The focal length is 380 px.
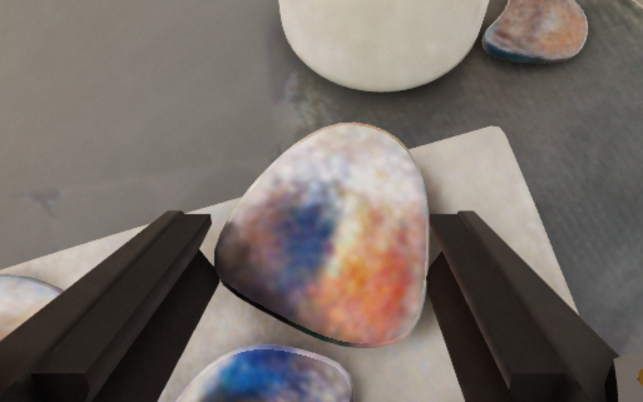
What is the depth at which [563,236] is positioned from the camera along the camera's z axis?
0.674ft

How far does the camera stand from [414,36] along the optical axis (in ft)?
0.59

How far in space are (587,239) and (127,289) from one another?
0.742 ft

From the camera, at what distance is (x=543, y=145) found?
0.22m

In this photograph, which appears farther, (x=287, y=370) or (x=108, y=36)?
(x=108, y=36)

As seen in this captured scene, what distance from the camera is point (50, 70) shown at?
25.3 centimetres

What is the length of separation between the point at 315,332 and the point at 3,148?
0.815 ft

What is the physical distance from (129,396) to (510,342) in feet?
0.21

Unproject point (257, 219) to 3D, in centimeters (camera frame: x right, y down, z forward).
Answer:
(-1.8, 0.5, 11.1)

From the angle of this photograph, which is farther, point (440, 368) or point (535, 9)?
point (535, 9)

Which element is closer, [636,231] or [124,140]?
[636,231]

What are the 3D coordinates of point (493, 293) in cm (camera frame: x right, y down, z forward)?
(3.2, 1.7, 6.8)

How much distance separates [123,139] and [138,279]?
19.1 cm

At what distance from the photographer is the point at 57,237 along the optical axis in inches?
9.11

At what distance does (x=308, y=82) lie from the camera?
23.6 centimetres

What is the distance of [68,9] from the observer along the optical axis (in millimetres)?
261

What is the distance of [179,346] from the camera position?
8.6 cm
